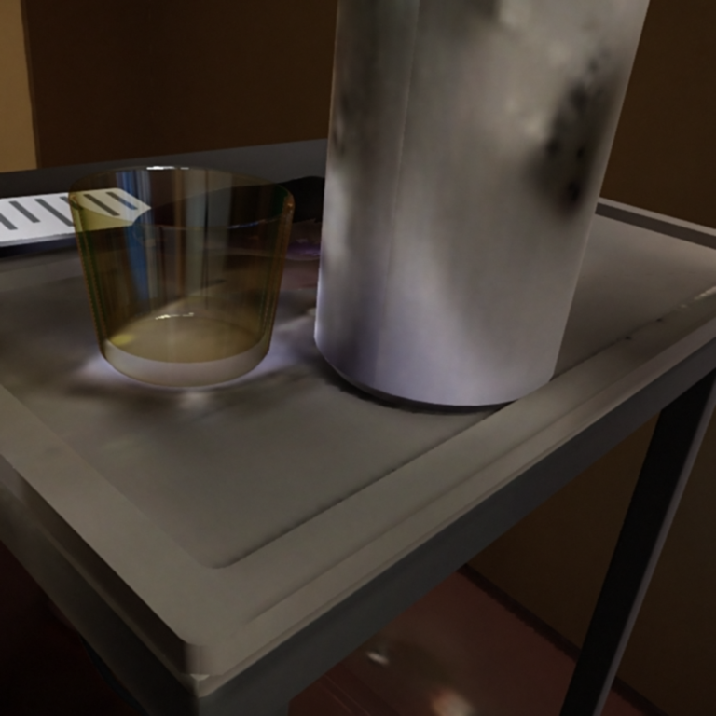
1. When you look at this photo, can you tell me which of the two, the spot at (699,560) or the drinking glass seen at (191,268), is positioned farther away from the camera that took it?
the spot at (699,560)
2. camera to the spot at (356,282) distance pls
No need to be exact. Don't use digits.
nine inches
3. Quick one: depth of the spot at (453,12)? No need to be exact. Don't use digits.
seven inches
